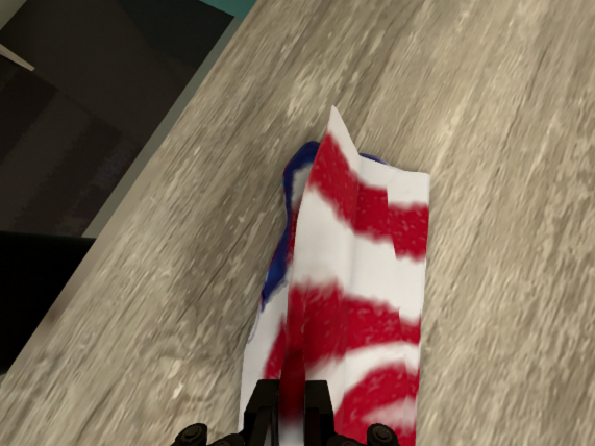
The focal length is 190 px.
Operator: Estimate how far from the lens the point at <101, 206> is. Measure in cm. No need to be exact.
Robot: 109 cm
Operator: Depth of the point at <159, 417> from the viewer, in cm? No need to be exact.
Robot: 13 cm
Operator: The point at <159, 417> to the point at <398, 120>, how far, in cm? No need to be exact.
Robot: 28 cm
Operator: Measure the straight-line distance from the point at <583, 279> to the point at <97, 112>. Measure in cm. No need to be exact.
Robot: 184 cm
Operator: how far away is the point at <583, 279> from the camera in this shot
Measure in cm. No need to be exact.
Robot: 13 cm
